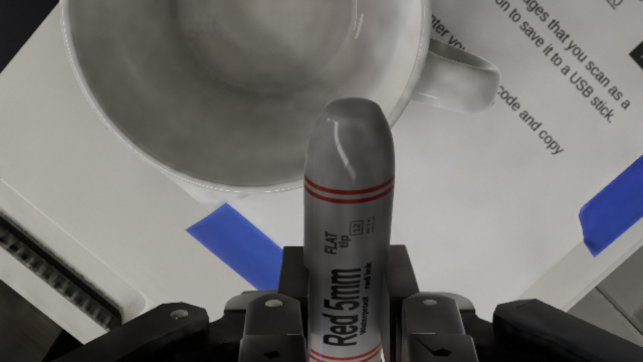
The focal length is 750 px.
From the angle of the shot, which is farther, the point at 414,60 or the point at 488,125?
the point at 488,125

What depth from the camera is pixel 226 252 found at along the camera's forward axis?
36.0 centimetres

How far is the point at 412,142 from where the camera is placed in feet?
1.128

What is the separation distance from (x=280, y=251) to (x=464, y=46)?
0.421 feet

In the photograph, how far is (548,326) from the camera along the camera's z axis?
144 millimetres

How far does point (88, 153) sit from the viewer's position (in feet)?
1.137

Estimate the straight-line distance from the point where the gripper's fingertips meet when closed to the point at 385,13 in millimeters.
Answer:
141

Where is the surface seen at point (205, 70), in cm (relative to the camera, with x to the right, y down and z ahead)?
(-5.1, -4.8, 32.6)

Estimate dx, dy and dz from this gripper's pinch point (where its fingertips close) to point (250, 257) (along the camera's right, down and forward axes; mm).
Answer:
(-40, 10, 158)

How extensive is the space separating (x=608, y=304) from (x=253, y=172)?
10.88 inches

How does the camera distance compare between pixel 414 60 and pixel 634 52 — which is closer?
pixel 414 60

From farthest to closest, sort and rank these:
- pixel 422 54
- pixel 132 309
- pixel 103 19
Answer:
pixel 132 309, pixel 103 19, pixel 422 54

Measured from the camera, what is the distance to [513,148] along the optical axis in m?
0.344

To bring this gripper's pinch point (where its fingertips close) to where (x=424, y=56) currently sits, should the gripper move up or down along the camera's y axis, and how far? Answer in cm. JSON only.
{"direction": "up", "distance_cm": 6.8}

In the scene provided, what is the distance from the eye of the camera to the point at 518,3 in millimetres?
326

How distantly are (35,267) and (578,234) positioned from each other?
0.265 meters

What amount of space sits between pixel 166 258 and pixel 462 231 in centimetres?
14.3

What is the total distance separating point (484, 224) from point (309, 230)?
0.198 m

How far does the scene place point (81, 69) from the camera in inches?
9.64

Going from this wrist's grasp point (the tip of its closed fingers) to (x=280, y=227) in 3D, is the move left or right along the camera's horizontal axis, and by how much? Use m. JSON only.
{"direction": "left", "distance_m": 0.026}

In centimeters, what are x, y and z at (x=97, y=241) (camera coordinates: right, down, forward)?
(-10.7, 2.9, 35.9)

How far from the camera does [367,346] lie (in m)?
0.198

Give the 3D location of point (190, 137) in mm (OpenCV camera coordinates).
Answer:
(-51, -17, 290)

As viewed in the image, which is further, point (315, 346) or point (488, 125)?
point (488, 125)

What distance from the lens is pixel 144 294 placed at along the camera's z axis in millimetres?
367

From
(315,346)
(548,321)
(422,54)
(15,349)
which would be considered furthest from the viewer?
(15,349)

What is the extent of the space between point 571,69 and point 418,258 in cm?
11.2
